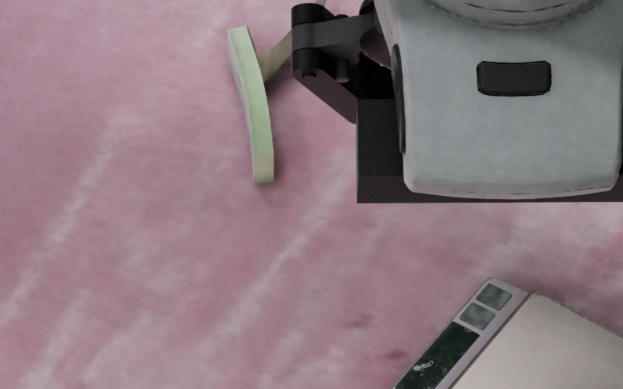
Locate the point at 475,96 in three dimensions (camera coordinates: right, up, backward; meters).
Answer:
(0.048, 0.029, -0.697)

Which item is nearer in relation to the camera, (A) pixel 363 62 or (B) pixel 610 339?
(A) pixel 363 62

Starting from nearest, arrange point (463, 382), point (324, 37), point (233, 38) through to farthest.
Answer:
1. point (324, 37)
2. point (463, 382)
3. point (233, 38)

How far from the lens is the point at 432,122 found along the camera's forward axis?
0.697m

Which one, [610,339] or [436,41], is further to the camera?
[610,339]

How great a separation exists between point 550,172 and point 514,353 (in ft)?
0.797

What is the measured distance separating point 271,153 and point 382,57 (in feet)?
0.661

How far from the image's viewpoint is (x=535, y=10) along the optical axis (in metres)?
0.687

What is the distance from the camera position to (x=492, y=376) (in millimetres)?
923

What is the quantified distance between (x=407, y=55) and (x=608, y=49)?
5.9cm

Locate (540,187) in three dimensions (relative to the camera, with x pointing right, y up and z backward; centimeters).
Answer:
(6.7, 0.2, -70.0)

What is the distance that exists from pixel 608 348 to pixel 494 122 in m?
0.256

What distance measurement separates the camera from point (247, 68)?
1.033m

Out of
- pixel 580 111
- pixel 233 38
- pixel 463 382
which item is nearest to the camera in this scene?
pixel 580 111

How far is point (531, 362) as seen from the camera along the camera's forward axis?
3.041 feet

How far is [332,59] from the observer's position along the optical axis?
0.824 metres

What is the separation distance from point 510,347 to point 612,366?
0.040 m

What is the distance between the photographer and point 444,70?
697 mm

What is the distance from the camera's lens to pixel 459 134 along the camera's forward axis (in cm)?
69.6

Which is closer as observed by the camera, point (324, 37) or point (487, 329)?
point (324, 37)

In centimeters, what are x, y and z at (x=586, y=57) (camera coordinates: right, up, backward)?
(8.0, 4.0, -69.8)

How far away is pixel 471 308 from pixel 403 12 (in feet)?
0.908

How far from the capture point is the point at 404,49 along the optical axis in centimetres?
69.8
